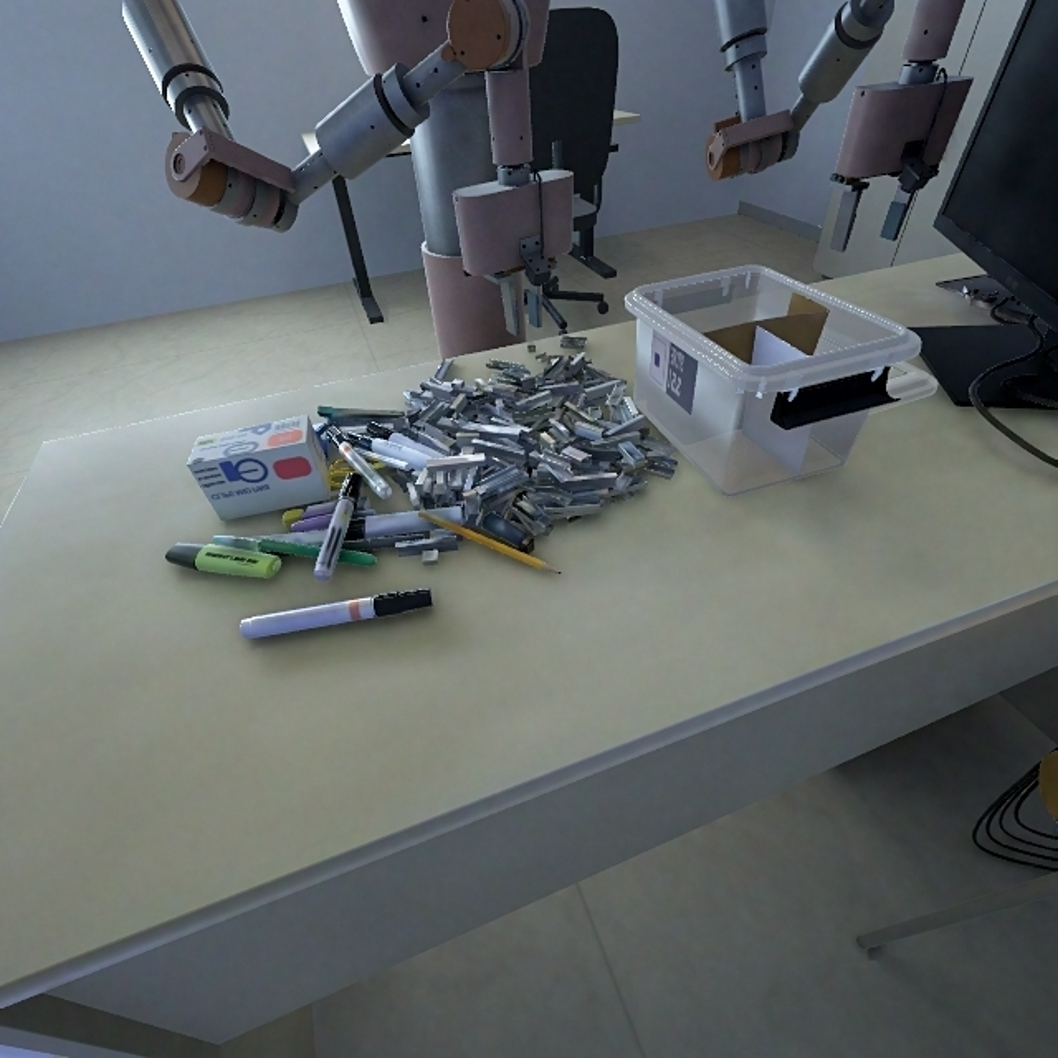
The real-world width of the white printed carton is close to 8 cm.
